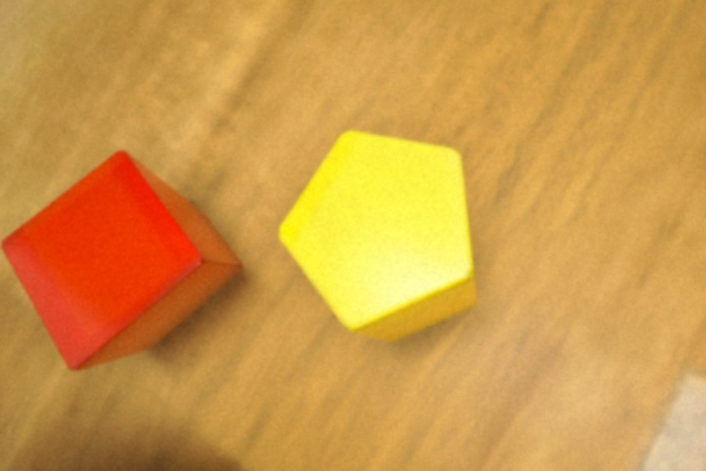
Does the yellow block near column 389, row 211 have a width larger than 8 centimetres?
Nope

The yellow block near column 389, row 211 is how far from the red cube near column 167, row 259? Round it. Don't use digits.
Six centimetres

